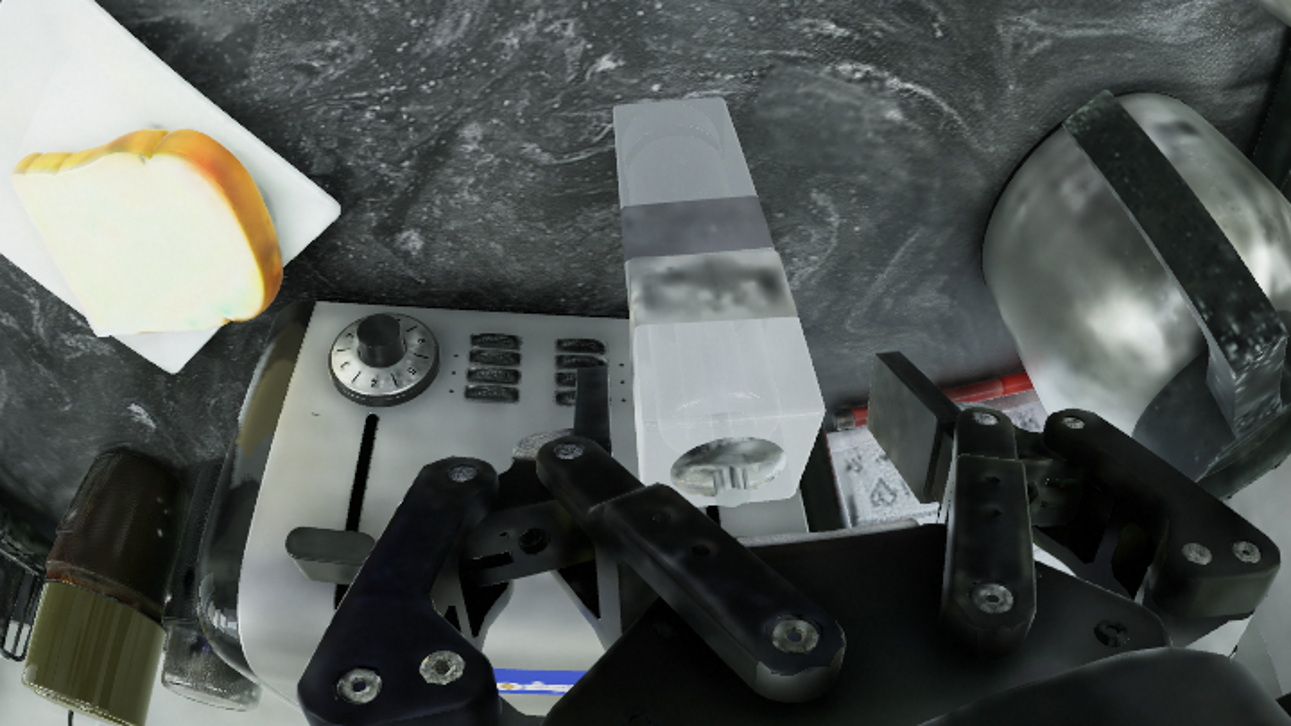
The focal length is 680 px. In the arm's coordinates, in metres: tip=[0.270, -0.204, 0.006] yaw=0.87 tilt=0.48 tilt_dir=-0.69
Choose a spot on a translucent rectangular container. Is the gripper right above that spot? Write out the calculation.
Translucent rectangular container: at (732, 348)
Going straight down, the gripper lands at: (714, 264)
Offset right in the image ~ 0.000 m
Offset up in the image ~ 0.004 m
Image right, in the arm's axes = (cos(yaw), sin(yaw)) = (cos(0.87), sin(0.87)) = (0.645, 0.764)
Image up, in the arm's axes = (-sin(yaw), cos(yaw)) = (-0.764, 0.645)
Move = offset right * image right + offset up * image up = 0.000 * (0.645, 0.764) + 0.004 * (-0.764, 0.645) = (-0.003, 0.003) m
Target = tip + move = (0.270, -0.204) + (-0.003, 0.003) = (0.267, -0.201) m
Distance to move = sqrt((-0.003)**2 + 0.003**2) = 0.004 m
Lined up (within 0.02 m)? 0.004 < 0.02, so yes
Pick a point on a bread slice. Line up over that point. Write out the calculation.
Bread slice: at (128, 228)
Going straight down, the gripper lands at: (714, 264)
Offset right in the image ~ -0.247 m
Offset up in the image ~ -0.017 m, ignoring height (the point only appears above the landing spot because of the viewpoint)
Image right, in the arm's axes = (cos(yaw), sin(yaw)) = (cos(0.87), sin(0.87)) = (0.645, 0.764)
Image up, in the arm's axes = (-sin(yaw), cos(yaw)) = (-0.764, 0.645)
Move = offset right * image right + offset up * image up = -0.247 * (0.645, 0.764) + (-0.017) * (-0.764, 0.645) = (-0.146, -0.200) m
Target = tip + move = (0.270, -0.204) + (-0.146, -0.200) = (0.124, -0.404) m
Distance to move = sqrt((-0.146)**2 + (-0.200)**2) = 0.248 m
Already lined up (within 0.02 m)? 0.248 >= 0.02, so no
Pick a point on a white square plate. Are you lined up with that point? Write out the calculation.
White square plate: at (95, 72)
Going straight down, the gripper lands at: (714, 264)
Offset right in the image ~ -0.246 m
Offset up in the image ~ 0.051 m
Image right, in the arm's axes = (cos(yaw), sin(yaw)) = (cos(0.87), sin(0.87)) = (0.645, 0.764)
Image up, in the arm's axes = (-sin(yaw), cos(yaw)) = (-0.764, 0.645)
Move = offset right * image right + offset up * image up = -0.246 * (0.645, 0.764) + 0.051 * (-0.764, 0.645) = (-0.198, -0.155) m
Target = tip + move = (0.270, -0.204) + (-0.198, -0.155) = (0.072, -0.359) m
Distance to move = sqrt((-0.198)**2 + (-0.155)**2) = 0.251 m
Lined up (within 0.02 m)? 0.251 >= 0.02, so no
